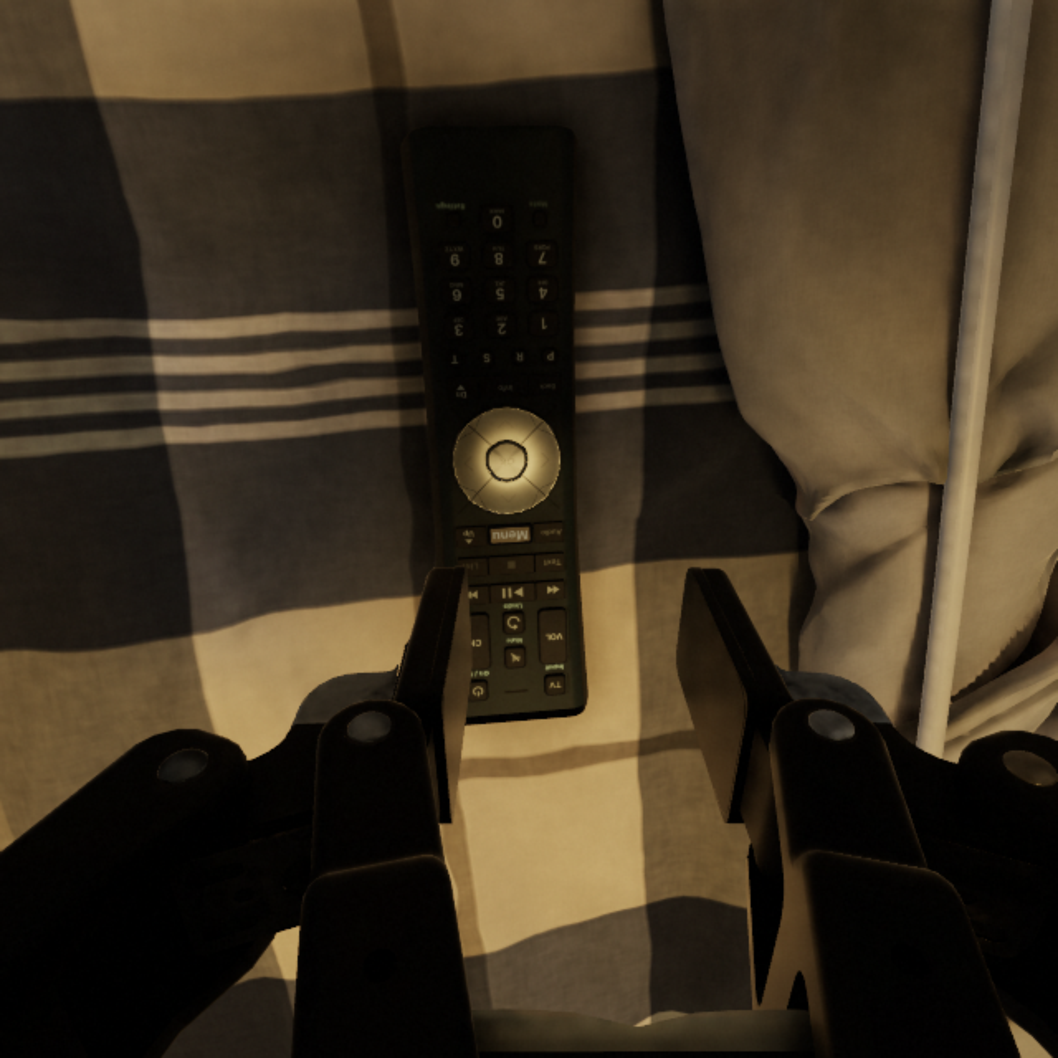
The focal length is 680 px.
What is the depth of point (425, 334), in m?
0.207
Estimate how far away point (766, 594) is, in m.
0.250
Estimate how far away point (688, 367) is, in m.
0.228
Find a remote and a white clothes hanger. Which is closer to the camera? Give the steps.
Remote: pixel (480, 394), depth ≈ 20.6 cm
White clothes hanger: pixel (964, 467), depth ≈ 17.5 cm
Comparison: 17.5 < 20.6
Closer: white clothes hanger
